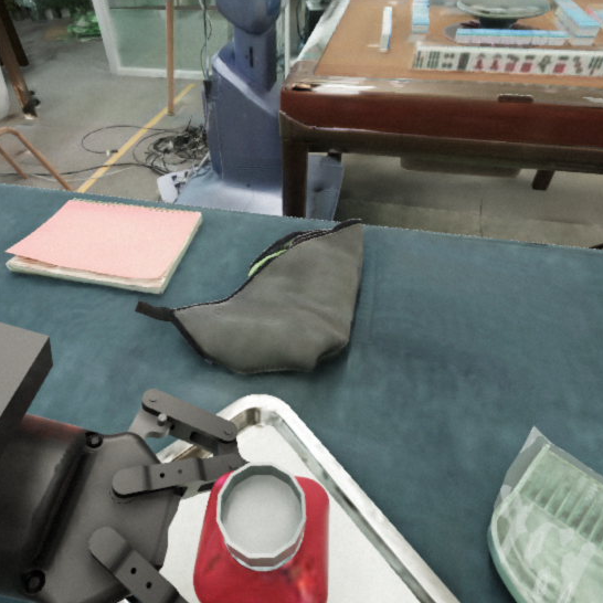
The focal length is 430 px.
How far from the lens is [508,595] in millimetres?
314

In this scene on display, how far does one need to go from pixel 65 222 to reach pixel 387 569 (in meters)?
0.55

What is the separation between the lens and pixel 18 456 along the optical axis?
0.18m

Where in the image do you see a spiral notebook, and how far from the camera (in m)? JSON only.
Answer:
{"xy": [145, 242], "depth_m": 0.538}

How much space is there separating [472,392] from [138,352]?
0.33 m

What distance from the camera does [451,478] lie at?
366mm

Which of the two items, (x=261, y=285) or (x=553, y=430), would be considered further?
(x=261, y=285)

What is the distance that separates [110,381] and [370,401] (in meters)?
0.26

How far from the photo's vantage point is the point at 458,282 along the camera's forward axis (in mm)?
519

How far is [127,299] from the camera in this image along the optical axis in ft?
1.60

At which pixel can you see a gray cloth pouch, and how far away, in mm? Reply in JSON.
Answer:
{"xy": [295, 329], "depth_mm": 406}

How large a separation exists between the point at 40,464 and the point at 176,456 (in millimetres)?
182

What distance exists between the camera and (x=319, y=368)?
432mm

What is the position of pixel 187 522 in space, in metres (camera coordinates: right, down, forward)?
(-0.090, 0.171, 0.329)

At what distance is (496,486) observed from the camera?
14.30 inches

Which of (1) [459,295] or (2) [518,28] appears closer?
(1) [459,295]

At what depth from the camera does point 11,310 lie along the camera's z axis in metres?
0.47

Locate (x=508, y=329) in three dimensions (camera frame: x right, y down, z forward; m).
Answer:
(0.215, 0.029, 0.473)

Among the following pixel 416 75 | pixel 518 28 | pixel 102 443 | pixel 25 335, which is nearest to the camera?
pixel 25 335

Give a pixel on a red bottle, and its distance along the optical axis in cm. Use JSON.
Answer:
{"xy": [273, 546], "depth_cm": 16.8}
